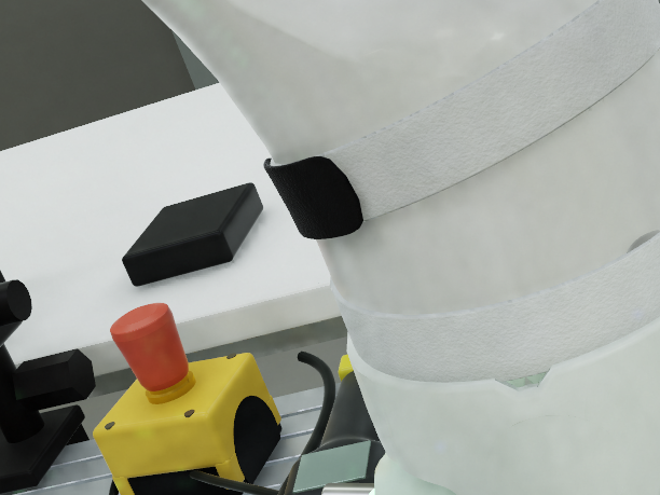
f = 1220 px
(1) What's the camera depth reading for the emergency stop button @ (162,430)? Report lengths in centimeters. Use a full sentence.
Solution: Relative to the camera, the emergency stop button @ (162,430) sits at a depth of 63.4 cm.
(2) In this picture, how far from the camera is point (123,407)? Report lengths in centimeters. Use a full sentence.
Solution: Along the camera's viewing axis, point (123,407) is 66.5 cm out.
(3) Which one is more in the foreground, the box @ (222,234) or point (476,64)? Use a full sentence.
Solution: Between the box @ (222,234) and point (476,64), the one that comes first in depth is point (476,64).
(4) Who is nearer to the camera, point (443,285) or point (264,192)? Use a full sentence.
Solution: Between point (264,192) and point (443,285), the nearer to the camera turns out to be point (443,285).
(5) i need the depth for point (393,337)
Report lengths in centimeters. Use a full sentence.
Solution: The range from the camera to point (393,337) is 32.5 cm.
